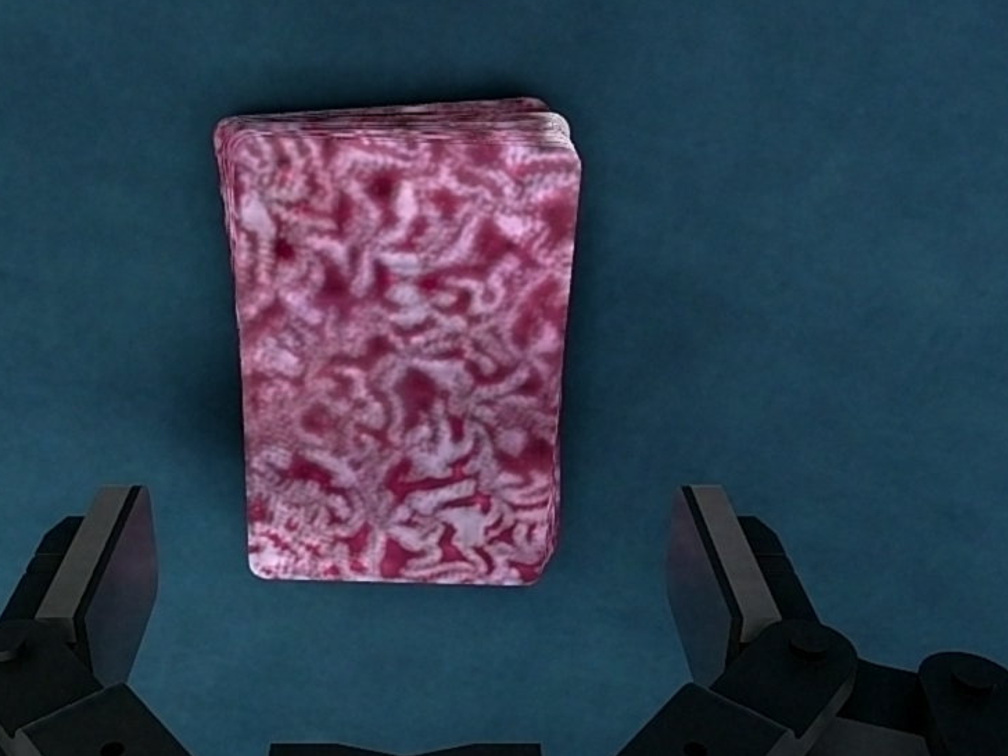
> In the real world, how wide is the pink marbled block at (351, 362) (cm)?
roughly 5.7 cm
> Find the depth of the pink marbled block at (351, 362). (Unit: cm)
20.2 cm, roughly.
